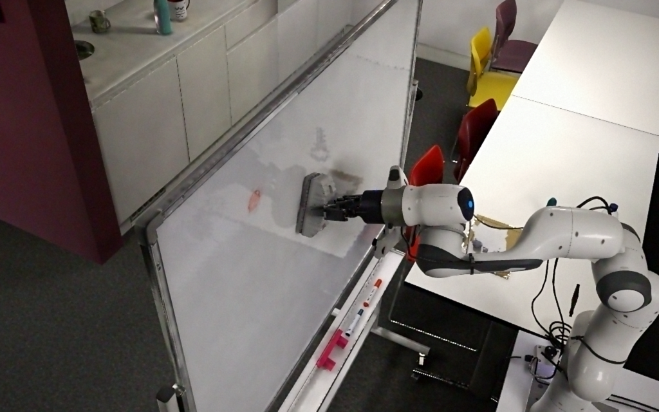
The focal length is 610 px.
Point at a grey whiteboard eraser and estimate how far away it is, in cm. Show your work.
Location: (321, 192)
Edges: (313, 236), (324, 173)
Apparent span = sqrt((324 - 313)^2 + (236 - 173)^2) = 64 px
Actual span ≈ 14.5 cm
Distance = focal length * actual span / apparent span = 610 * 14.5 / 64 = 138.2 cm
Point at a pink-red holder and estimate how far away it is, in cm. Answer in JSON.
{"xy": [332, 343], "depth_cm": 199.5}
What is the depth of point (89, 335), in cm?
284.0
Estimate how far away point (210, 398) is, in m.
1.28
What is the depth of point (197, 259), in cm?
105.6
